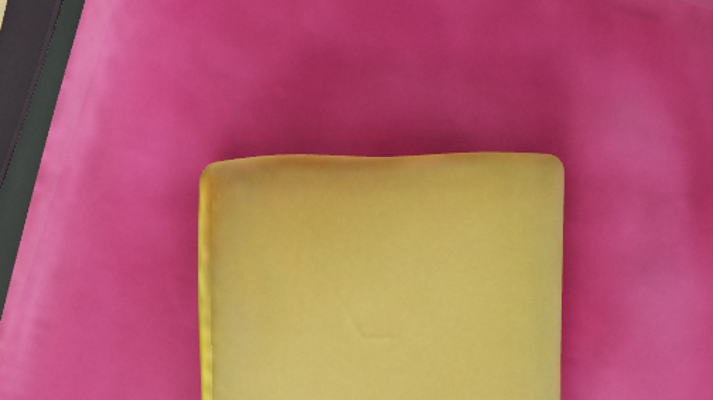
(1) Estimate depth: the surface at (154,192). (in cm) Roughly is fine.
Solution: 23
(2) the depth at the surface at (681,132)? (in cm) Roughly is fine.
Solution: 23
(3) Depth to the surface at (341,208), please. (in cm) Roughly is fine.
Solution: 19
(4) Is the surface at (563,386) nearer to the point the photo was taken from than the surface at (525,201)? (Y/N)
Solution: N
